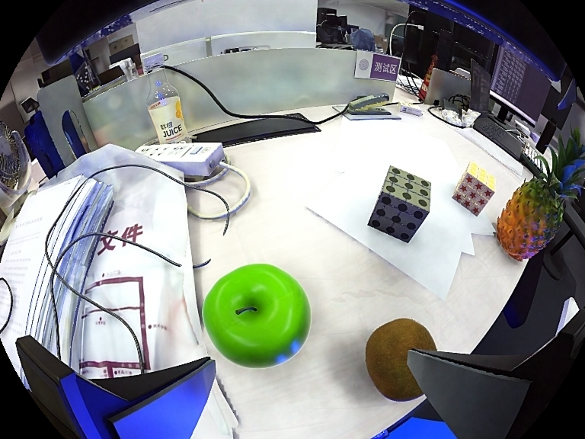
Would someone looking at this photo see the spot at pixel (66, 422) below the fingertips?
Yes.
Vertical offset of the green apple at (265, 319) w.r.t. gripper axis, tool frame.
Up 1.2 cm.
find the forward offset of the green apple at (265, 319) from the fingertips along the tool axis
Approx. 4.1 cm.
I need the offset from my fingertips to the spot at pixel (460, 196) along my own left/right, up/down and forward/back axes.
Right 26.5 cm / up 13.0 cm / forward 18.4 cm.
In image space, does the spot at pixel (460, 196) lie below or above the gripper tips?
Above.
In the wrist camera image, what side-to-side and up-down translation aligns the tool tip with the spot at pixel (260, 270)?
Left 2.9 cm / up 4.0 cm.
